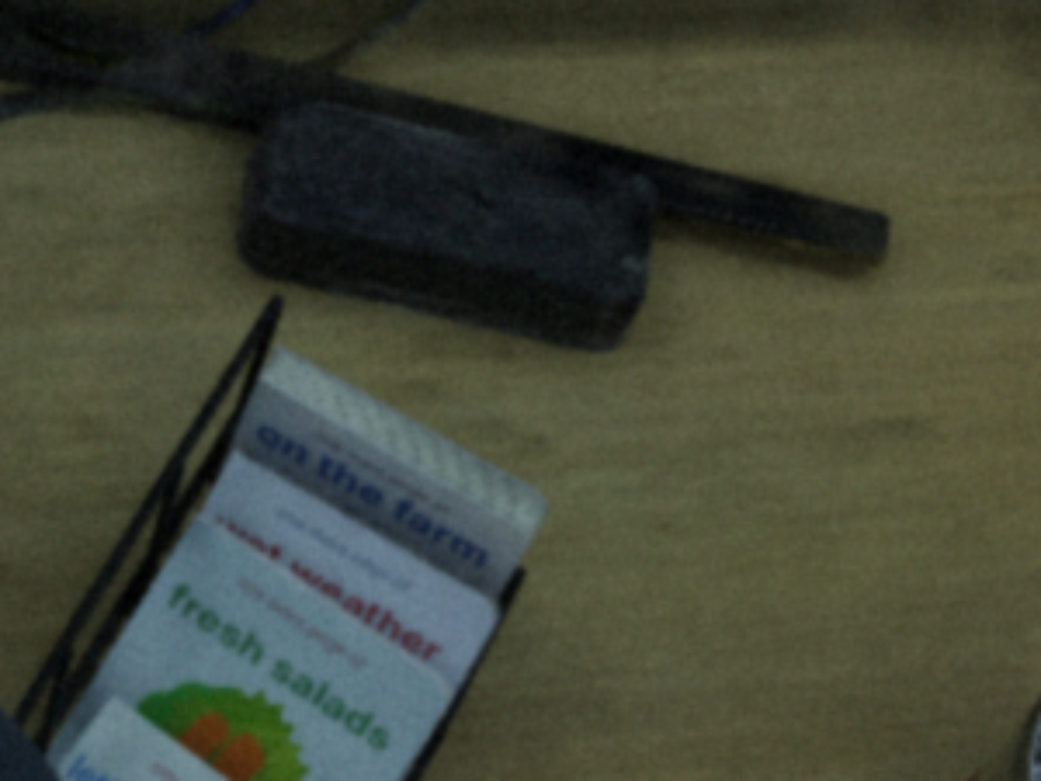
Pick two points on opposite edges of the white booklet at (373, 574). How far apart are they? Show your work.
Actual span ≈ 9.0 cm
Edge pixels: (225, 464), (481, 654)
Span in the image = √((481 - 225)² + (654 - 464)²) = 319 px
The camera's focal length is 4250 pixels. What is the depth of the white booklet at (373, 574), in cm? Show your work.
Distance from the camera = focal length · actual span / span in the image = 4250 · 9.0 / 319 = 119.9 cm
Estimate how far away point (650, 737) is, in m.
1.279
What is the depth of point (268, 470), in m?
1.196
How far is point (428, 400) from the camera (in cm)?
131.3
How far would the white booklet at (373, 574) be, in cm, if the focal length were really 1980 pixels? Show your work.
Distance from the camera = focal length · actual span / span in the image = 1980 · 9.0 / 319 = 55.9 cm
